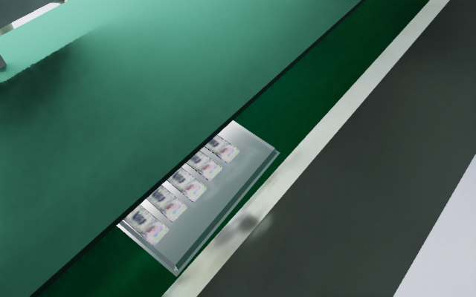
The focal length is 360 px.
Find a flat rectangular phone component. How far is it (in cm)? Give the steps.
Location: (138, 216)
Endpoints: (139, 233), (154, 216)
Apparent size = sqrt((154 - 139)^2 + (233 - 216)^2) = 23 px
True size: about 6.0 cm
Depth = focal length * true size / apparent size = 360 * 6.0 / 23 = 93.9 cm
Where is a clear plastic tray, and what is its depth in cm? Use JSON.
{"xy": [177, 255], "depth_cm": 95.7}
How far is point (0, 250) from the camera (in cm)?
48.6
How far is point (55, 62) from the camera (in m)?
0.664
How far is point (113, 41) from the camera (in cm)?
70.2
